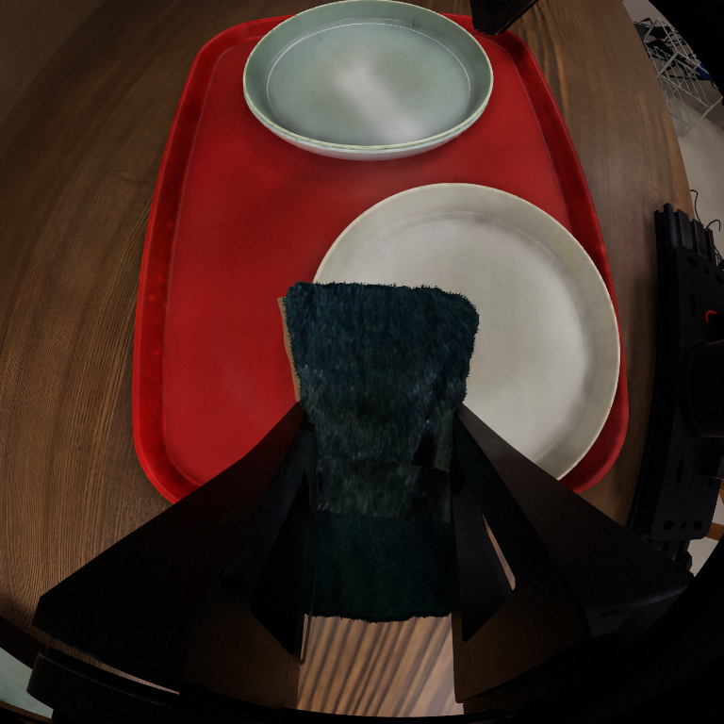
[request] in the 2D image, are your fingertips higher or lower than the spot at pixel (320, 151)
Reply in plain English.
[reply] In the 2D image, the fingertips appear lower than the spot at pixel (320, 151).
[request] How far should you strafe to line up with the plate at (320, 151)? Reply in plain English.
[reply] Something like 3.2 centimeters to the left.
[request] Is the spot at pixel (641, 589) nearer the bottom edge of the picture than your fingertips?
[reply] Yes.
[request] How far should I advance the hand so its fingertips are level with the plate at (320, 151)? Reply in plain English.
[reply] Roughly 17.2 centimeters.
